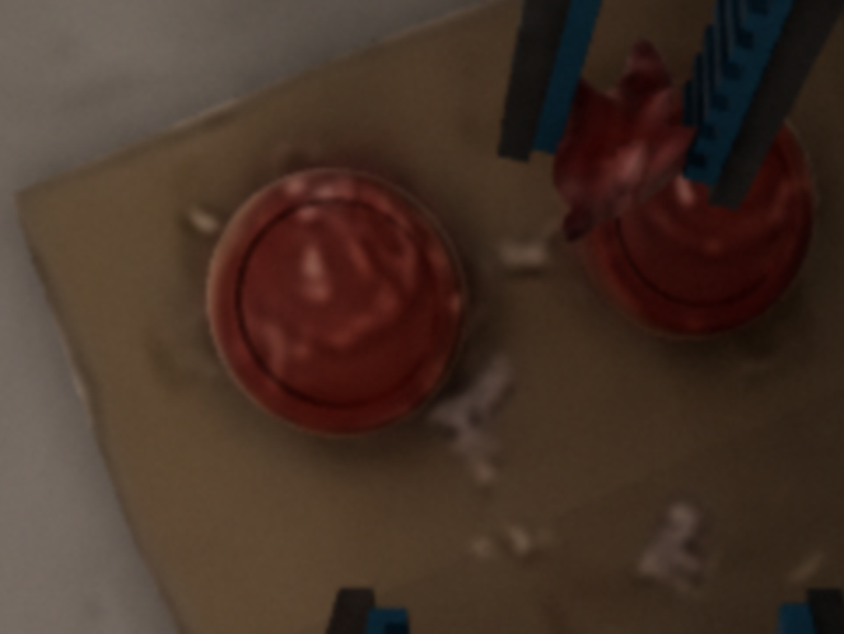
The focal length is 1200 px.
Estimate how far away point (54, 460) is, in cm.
19.4
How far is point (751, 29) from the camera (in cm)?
12.1
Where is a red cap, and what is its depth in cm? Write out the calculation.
Pixel: (362, 317)
Edges: (217, 242), (454, 361)
Size in pixels = √((454 − 217)² + (361 − 242)²) = 265 px
Physical size ≈ 4.0 cm
Depth = focal length × physical size ÷ size in pixels = 1200 × 4.0 ÷ 265 = 18.1 cm
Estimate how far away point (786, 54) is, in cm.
12.2
